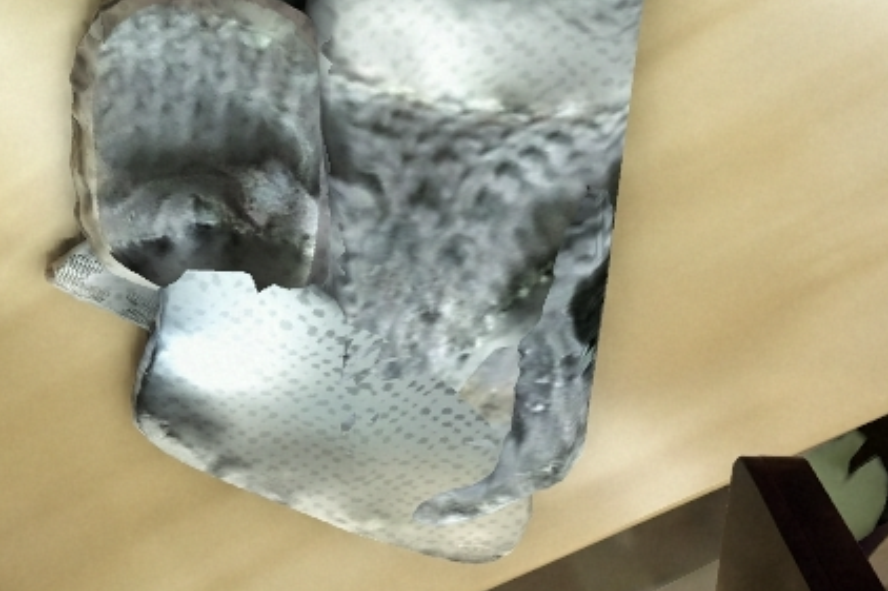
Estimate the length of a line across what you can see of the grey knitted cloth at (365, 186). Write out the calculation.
True size ≈ 11.1 cm
Edge pixels: (71, 145), (614, 221)
Size in the image = √((614 − 71)² + (221 − 145)²) = 548 px
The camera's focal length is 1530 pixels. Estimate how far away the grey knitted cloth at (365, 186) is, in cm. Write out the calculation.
Depth = focal length × true size ÷ size in the image = 1530 × 11.1 ÷ 548 = 31.0 cm
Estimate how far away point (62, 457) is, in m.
0.368
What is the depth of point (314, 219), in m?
0.304
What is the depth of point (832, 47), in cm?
29.7
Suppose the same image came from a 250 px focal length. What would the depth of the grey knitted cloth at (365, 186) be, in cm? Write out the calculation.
Depth = focal length × true size ÷ size in the image = 250 × 11.1 ÷ 548 = 5.1 cm
